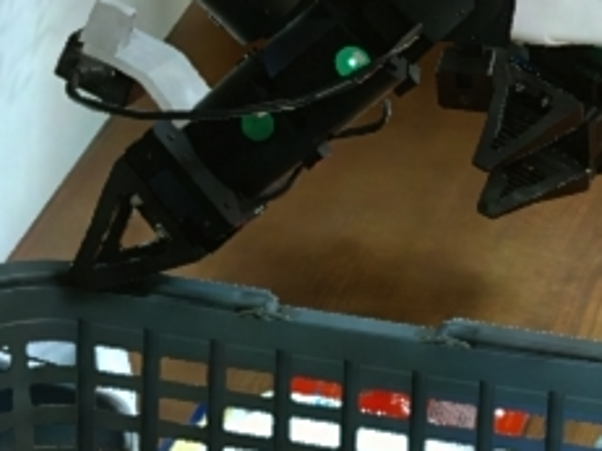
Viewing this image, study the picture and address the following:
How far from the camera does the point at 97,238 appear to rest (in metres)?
1.922

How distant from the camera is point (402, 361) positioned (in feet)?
6.257

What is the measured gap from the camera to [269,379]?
2.473m

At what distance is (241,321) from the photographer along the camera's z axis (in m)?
1.927

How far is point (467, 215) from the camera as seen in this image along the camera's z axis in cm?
272.5

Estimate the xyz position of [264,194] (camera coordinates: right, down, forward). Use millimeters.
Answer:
(-19, -16, 1922)

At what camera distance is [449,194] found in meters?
2.759

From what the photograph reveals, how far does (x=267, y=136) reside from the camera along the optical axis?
187.6cm

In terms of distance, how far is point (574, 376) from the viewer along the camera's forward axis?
1.882 metres

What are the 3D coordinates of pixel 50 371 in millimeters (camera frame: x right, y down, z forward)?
(-131, 76, 1965)

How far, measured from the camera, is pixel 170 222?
1892 millimetres
